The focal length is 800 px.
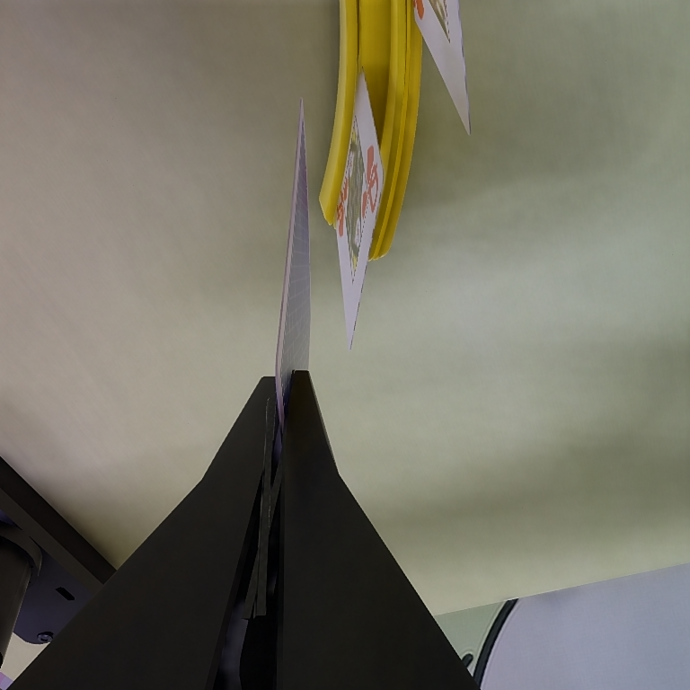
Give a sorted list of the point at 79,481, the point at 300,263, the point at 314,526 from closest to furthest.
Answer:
the point at 314,526, the point at 300,263, the point at 79,481

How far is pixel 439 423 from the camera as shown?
417 millimetres

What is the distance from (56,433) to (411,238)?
215mm

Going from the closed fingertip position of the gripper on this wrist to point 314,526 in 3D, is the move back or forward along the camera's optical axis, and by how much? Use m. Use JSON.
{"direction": "back", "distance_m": 0.046}

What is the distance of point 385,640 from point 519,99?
0.260m

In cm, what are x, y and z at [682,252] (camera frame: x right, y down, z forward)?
(14.6, -4.0, 34.7)

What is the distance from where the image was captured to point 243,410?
12.2 cm

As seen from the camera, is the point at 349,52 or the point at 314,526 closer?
the point at 314,526

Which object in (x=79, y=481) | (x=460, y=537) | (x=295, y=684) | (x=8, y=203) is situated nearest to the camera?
(x=295, y=684)

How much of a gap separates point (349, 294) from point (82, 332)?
0.165 m

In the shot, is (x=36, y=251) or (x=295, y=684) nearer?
(x=295, y=684)

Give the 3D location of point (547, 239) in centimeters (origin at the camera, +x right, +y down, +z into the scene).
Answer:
(8.6, -4.5, 34.1)

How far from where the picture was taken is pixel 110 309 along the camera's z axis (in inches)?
14.29

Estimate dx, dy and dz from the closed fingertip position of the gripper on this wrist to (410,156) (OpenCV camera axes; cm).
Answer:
(3.1, -7.4, 12.6)

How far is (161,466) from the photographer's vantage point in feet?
1.432

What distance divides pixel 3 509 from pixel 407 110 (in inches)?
11.79

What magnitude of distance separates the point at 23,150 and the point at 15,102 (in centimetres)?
2.0

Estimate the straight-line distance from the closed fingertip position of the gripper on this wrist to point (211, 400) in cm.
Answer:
27.1

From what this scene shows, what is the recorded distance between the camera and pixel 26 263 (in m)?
0.345

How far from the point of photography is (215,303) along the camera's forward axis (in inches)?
14.23

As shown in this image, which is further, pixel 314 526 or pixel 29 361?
pixel 29 361

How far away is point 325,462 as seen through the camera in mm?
106

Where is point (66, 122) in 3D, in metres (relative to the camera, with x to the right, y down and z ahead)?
(-0.105, -0.084, 0.303)

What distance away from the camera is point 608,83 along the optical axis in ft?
0.969

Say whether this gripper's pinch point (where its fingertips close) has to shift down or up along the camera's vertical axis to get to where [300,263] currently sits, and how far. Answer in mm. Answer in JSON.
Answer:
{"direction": "up", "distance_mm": 27}

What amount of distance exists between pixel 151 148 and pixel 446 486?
9.80 inches

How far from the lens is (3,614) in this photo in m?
0.398
